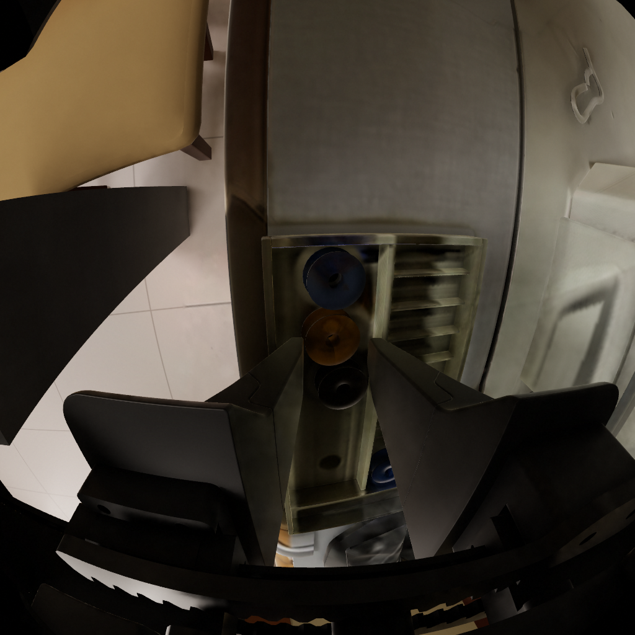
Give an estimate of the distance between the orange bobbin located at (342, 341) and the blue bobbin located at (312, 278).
2.8cm.
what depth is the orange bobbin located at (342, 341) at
11.8cm.
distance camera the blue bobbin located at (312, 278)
10.5cm.
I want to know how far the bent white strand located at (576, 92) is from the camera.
9.9cm.
